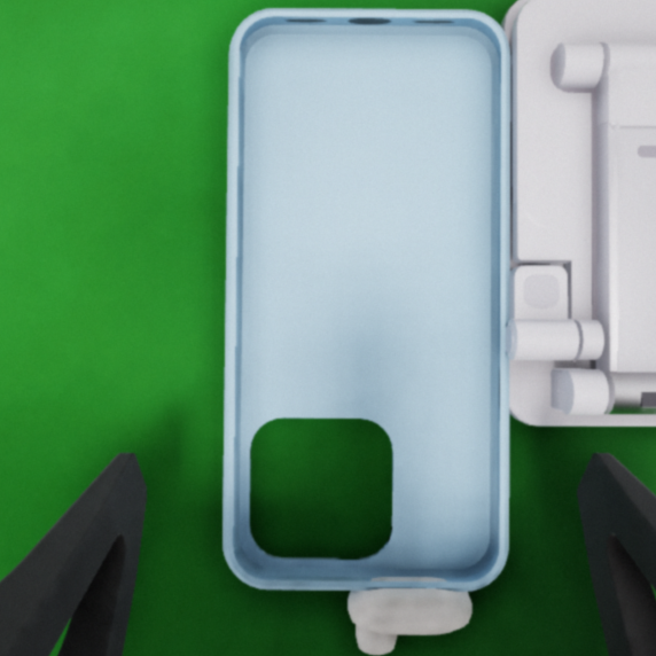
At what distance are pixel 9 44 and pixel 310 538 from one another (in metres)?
0.159

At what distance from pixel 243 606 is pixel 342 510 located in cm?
3.7

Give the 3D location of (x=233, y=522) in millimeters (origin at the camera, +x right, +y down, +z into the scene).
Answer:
(-24, 49, 160)

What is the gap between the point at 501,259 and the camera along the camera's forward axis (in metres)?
0.161

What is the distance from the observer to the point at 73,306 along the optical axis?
0.173 metres

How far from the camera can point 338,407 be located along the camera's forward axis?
0.169 meters

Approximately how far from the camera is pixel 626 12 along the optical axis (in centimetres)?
16.1

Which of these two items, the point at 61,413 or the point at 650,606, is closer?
the point at 650,606

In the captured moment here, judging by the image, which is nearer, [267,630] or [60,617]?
[60,617]

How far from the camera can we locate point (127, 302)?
0.172 metres

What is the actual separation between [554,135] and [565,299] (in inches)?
1.67

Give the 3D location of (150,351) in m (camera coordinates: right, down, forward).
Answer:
(-0.048, 0.006, 0.172)

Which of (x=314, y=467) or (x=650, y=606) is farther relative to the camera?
(x=314, y=467)

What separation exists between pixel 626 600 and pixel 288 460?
3.46 inches

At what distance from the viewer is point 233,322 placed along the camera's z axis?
161 mm

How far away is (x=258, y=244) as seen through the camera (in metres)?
0.170

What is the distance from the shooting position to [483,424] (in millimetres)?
169
